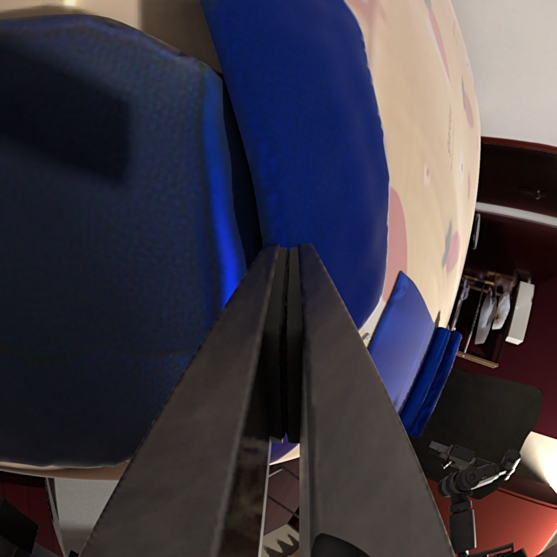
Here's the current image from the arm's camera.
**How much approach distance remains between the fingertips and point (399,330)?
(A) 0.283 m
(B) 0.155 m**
A

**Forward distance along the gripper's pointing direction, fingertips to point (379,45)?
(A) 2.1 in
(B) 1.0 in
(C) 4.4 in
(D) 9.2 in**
D

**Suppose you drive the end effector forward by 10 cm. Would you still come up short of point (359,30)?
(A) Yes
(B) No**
A

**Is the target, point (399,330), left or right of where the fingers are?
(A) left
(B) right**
B

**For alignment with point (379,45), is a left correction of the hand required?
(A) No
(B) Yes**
A

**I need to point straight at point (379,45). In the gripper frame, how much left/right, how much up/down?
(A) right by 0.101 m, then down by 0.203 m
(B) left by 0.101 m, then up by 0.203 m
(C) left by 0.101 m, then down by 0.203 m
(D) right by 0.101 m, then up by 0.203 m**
D

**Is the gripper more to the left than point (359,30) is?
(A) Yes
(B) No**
A

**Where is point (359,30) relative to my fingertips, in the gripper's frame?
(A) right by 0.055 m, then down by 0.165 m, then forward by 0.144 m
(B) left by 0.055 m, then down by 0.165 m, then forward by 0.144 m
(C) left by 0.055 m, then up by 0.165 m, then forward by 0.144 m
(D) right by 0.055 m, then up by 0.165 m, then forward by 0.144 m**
D

